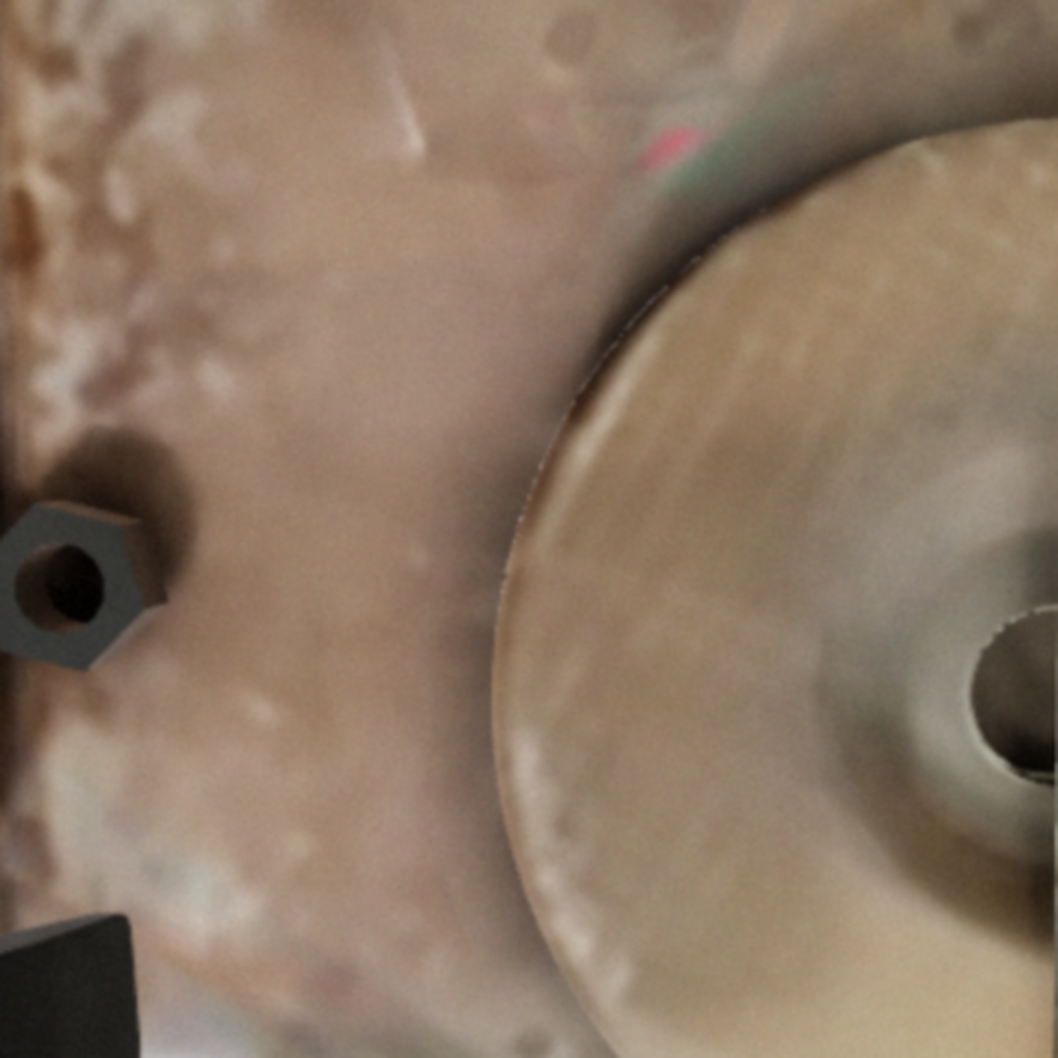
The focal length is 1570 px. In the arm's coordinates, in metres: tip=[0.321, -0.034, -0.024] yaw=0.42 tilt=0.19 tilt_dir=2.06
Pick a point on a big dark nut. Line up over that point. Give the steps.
Big dark nut: at (19, 633)
Spot straight below the gripper: (618, 785)
Gap right in the picture ≈ -0.075 m
Gap up in the picture ≈ 0.018 m
Picture right, in the arm's axes = (cos(yaw), sin(yaw)) = (cos(0.42), sin(0.42)) = (0.913, 0.408)
Picture up, in the arm's axes = (-sin(yaw), cos(yaw)) = (-0.408, 0.913)
Move = gap right × picture right + gap up × picture up = -0.075 × (0.913, 0.408) + 0.018 × (-0.408, 0.913) = (-0.076, -0.014) m
Target = tip + move = (0.321, -0.034) + (-0.076, -0.014) = (0.245, -0.048) m
Distance to move = √((-0.076)² + (-0.014)²) = 0.077 m
Already lined up (within 0.02 m)? 0.077 ≥ 0.02, so no
